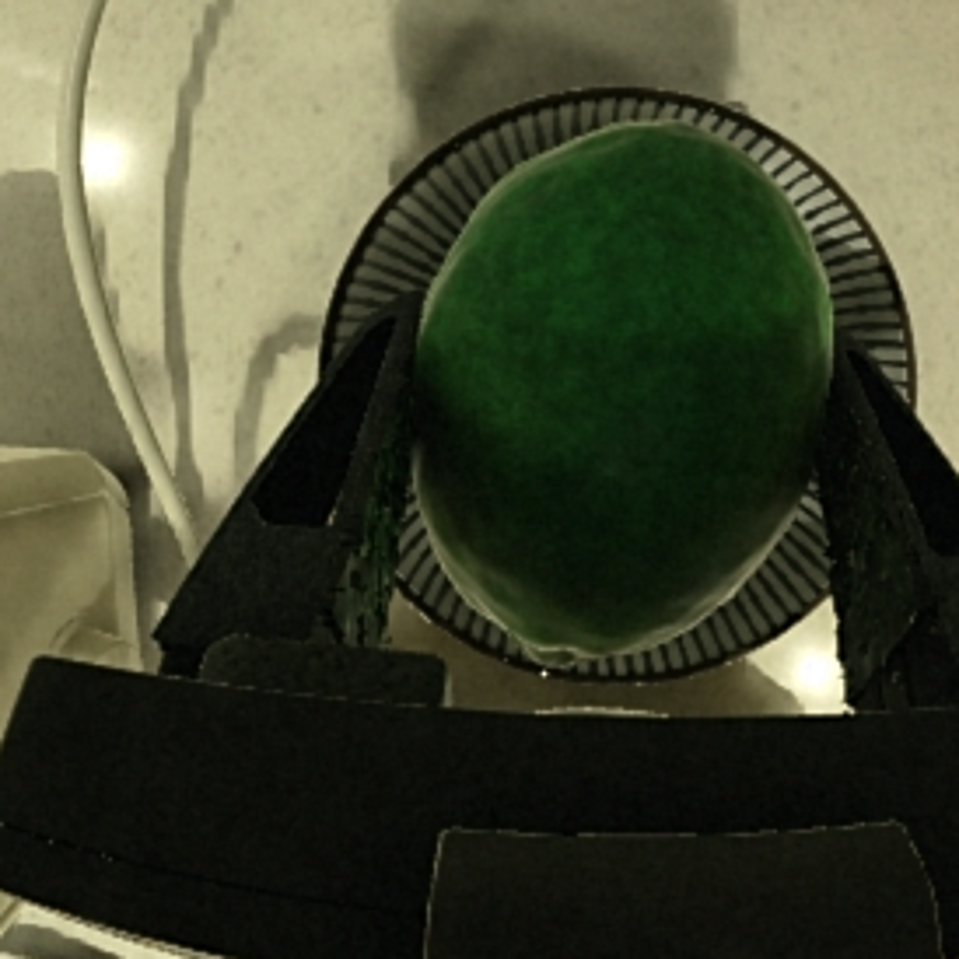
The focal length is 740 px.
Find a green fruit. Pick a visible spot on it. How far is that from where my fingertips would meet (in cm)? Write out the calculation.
Where the fingertips would meet: pixel (620, 347), depth ≈ 11.6 cm
Green fruit: pixel (656, 390), depth ≈ 8.1 cm
Forward = object depth - fingertip depth = 8.1 - 11.6 = -3.5 cm
Right of the fingertips ≈ 0.1 cm
Down from the fingertips ≈ 1.1 cm
Total distance = sqrt(forward^2 + right^2 + down^2) = sqrt((-3.5)^2 + 0.1^2 + 1.1^2) = 3.7 cm
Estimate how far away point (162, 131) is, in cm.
17.2
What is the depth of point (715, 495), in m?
0.086
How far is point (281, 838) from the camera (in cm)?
3.9
